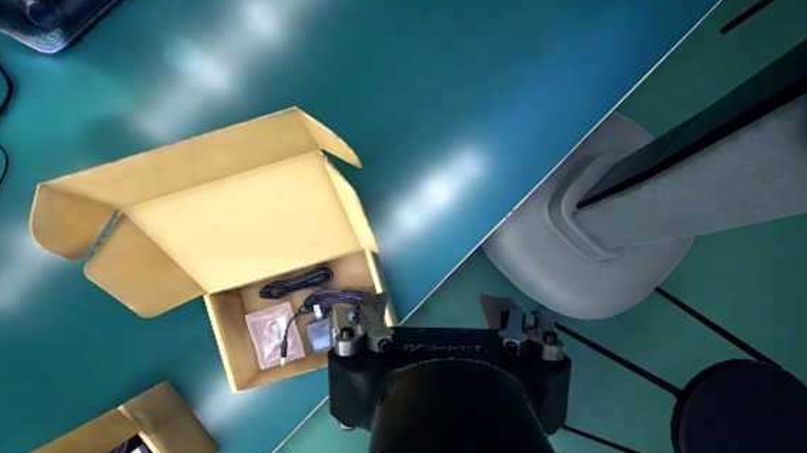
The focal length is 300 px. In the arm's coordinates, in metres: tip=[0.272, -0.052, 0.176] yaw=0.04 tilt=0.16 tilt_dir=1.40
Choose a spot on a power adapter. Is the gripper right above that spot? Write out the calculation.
Power adapter: pixel (321, 322)
Going straight down, the gripper lands at: (425, 278)
Gap right in the picture ~ -0.110 m
Gap up in the picture ~ -0.046 m
Picture right, in the arm's axes = (cos(yaw), sin(yaw)) = (cos(0.04), sin(0.04)) = (0.999, 0.040)
Picture up, in the arm's axes = (-sin(yaw), cos(yaw)) = (-0.040, 0.999)
Move = gap right * picture right + gap up * picture up = -0.110 * (0.999, 0.040) + (-0.046) * (-0.040, 0.999) = (-0.108, -0.050) m
Target = tip + move = (0.272, -0.052) + (-0.108, -0.050) = (0.164, -0.102) m
Length of the move = sqrt((-0.108)**2 + (-0.050)**2) = 0.119 m
Lined up (within 0.02 m)? 0.119 >= 0.02, so no
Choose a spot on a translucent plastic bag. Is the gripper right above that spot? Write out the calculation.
Translucent plastic bag: pixel (265, 328)
Going straight down, the gripper lands at: (425, 278)
Gap right in the picture ~ -0.172 m
Gap up in the picture ~ -0.054 m
Picture right, in the arm's axes = (cos(yaw), sin(yaw)) = (cos(0.04), sin(0.04)) = (0.999, 0.040)
Picture up, in the arm's axes = (-sin(yaw), cos(yaw)) = (-0.040, 0.999)
Move = gap right * picture right + gap up * picture up = -0.172 * (0.999, 0.040) + (-0.054) * (-0.040, 0.999) = (-0.170, -0.061) m
Target = tip + move = (0.272, -0.052) + (-0.170, -0.061) = (0.102, -0.113) m
Length of the move = sqrt((-0.170)**2 + (-0.061)**2) = 0.181 m
Lined up (within 0.02 m)? 0.181 >= 0.02, so no
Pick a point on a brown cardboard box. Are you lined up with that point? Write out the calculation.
Brown cardboard box: pixel (197, 241)
Going straight down, the gripper lands at: (425, 278)
Gap right in the picture ~ -0.196 m
Gap up in the picture ~ 0.038 m
Picture right, in the arm's axes = (cos(yaw), sin(yaw)) = (cos(0.04), sin(0.04)) = (0.999, 0.040)
Picture up, in the arm's axes = (-sin(yaw), cos(yaw)) = (-0.040, 0.999)
Move = gap right * picture right + gap up * picture up = -0.196 * (0.999, 0.040) + 0.038 * (-0.040, 0.999) = (-0.197, 0.030) m
Target = tip + move = (0.272, -0.052) + (-0.197, 0.030) = (0.075, -0.022) m
Length of the move = sqrt((-0.197)**2 + 0.030**2) = 0.199 m
Lined up (within 0.02 m)? 0.199 >= 0.02, so no
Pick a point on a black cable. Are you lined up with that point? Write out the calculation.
Black cable: pixel (297, 284)
Going straight down, the gripper lands at: (425, 278)
Gap right in the picture ~ -0.140 m
Gap up in the picture ~ -0.006 m
Picture right, in the arm's axes = (cos(yaw), sin(yaw)) = (cos(0.04), sin(0.04)) = (0.999, 0.040)
Picture up, in the arm's axes = (-sin(yaw), cos(yaw)) = (-0.040, 0.999)
Move = gap right * picture right + gap up * picture up = -0.140 * (0.999, 0.040) + (-0.006) * (-0.040, 0.999) = (-0.140, -0.012) m
Target = tip + move = (0.272, -0.052) + (-0.140, -0.012) = (0.132, -0.064) m
Length of the move = sqrt((-0.140)**2 + (-0.012)**2) = 0.141 m
Lined up (within 0.02 m)? 0.141 >= 0.02, so no
